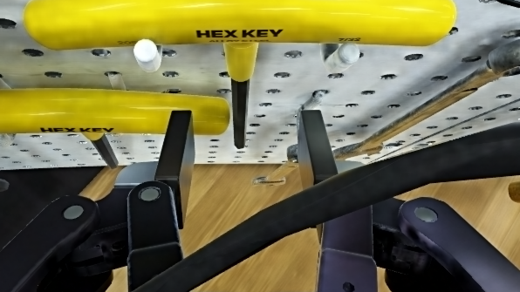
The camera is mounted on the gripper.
<question>How far back from the lens is the small wrench at pixel (287, 167) (centimetres)?</question>
<answer>It's 29 cm away.</answer>
<question>Moving forward 40 cm along where it's aimed, does the hand stay short of point (487, 186)?</question>
<answer>nope</answer>
<question>Find the left/right offset of the small wrench at pixel (287, 167) relative to the tips of the gripper. (in centimetres)</question>
<answer>Around 3 cm to the right.</answer>
<question>sideways + vertical offset from gripper axis to the large wrench at pixel (494, 69)
(in centimetres)</question>
<answer>Go 9 cm to the right and 2 cm up.</answer>
<question>Could you work out the full three-part move from my fingertips to point (470, 17) (centimetres)?</question>
<answer>7 cm to the right, 4 cm up and 1 cm forward from the fingertips.</answer>
<question>Should the TCP slide left or right to align with point (487, 186)?</question>
<answer>Right, I think.</answer>
<question>the depth at the large wrench at pixel (494, 69) (centimetres)?</question>
<answer>Somewhere near 15 cm.</answer>
